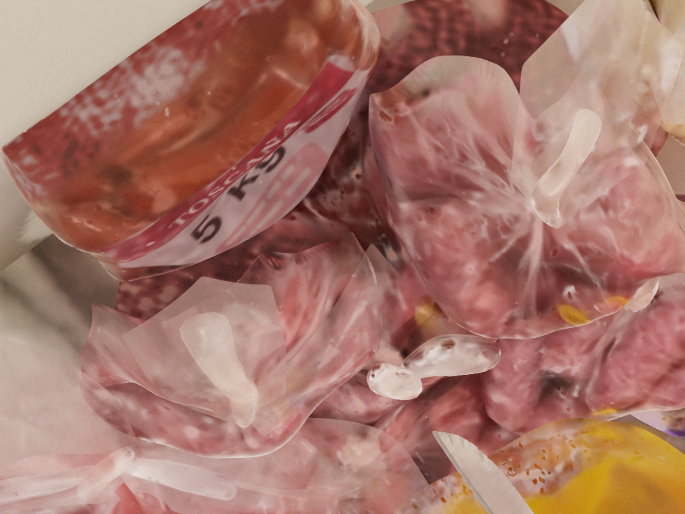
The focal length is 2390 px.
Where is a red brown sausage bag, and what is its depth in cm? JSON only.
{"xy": [164, 197], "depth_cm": 136.7}
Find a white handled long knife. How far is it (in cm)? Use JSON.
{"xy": [492, 496], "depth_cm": 105.5}
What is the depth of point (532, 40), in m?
1.50
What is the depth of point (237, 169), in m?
1.38
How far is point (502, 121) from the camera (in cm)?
141.6
